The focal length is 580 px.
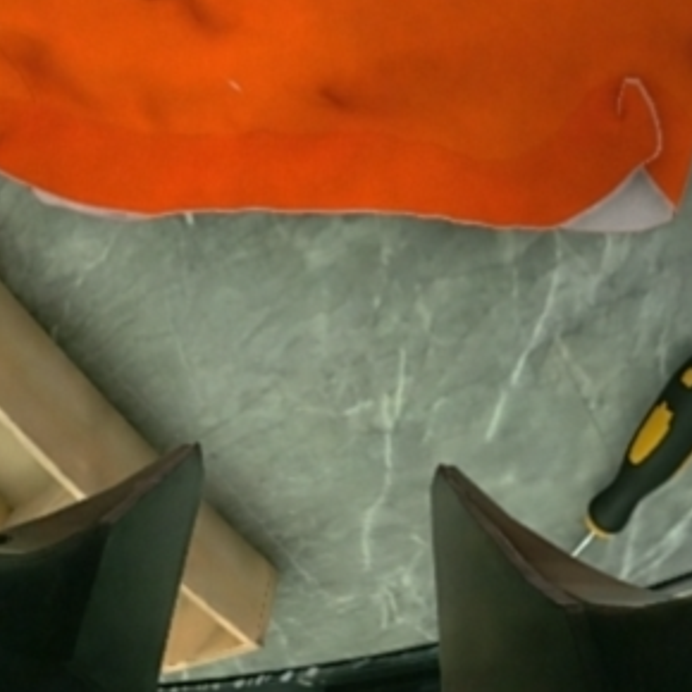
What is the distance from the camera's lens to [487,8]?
0.162m

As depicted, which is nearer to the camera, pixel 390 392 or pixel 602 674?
pixel 602 674

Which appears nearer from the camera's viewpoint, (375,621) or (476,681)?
(476,681)

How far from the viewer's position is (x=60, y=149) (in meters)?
0.175

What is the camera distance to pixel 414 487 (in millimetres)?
266

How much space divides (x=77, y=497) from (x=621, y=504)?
23.7cm

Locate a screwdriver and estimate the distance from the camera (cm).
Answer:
(688, 416), 20.4 cm

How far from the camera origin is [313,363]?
239 mm

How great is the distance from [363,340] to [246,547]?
0.442 feet

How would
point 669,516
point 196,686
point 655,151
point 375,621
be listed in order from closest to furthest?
point 655,151
point 669,516
point 375,621
point 196,686

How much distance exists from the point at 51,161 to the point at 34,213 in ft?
0.165

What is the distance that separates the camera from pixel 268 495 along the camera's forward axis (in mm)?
275

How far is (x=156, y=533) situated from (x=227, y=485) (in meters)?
0.168

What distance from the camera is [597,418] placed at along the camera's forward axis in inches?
9.47

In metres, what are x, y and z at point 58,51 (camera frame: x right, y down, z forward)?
(-0.096, -0.104, 0.166)

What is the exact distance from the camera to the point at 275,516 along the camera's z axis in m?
0.282

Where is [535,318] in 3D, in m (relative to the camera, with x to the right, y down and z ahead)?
(0.074, -0.012, 0.222)

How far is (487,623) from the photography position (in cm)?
8.9
